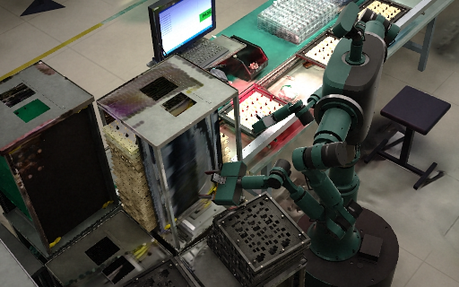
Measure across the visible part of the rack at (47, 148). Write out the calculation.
Physical span ≈ 66.9 cm
Edges: (25, 68), (70, 241)
Span in pixels = √((70 - 25)² + (241 - 68)²) = 179 px
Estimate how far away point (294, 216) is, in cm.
308.6
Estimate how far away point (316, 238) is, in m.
2.57
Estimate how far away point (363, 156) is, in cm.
337.9
